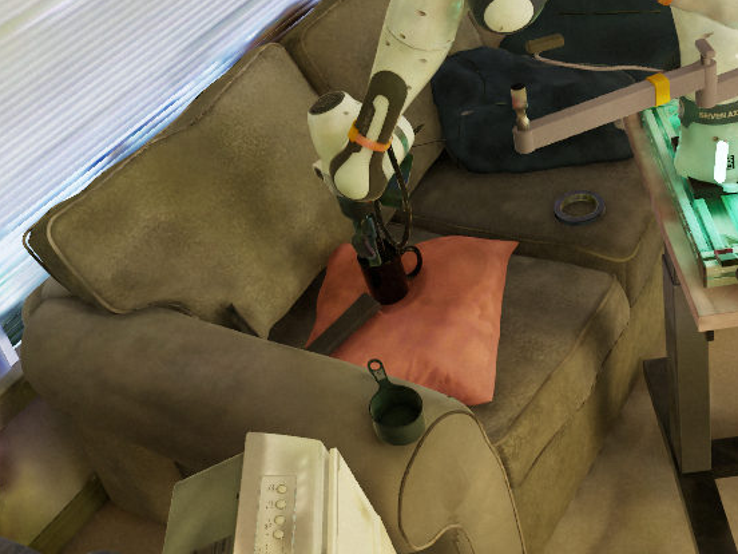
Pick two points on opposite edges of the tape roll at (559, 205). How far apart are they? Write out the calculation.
True span: about 10.8 cm
Edges: (553, 208), (603, 208)
Span in pixels = 603 - 553 = 50 px
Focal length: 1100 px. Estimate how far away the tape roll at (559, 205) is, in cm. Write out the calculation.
Distance from the camera = focal length * true span / span in pixels = 1100 * 10.8 / 50 = 237.6 cm
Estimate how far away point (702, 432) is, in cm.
212.2
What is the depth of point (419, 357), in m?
2.023
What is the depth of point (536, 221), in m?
2.403
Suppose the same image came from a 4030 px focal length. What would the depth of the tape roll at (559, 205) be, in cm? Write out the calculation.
Distance from the camera = focal length * true span / span in pixels = 4030 * 10.8 / 50 = 870.5 cm
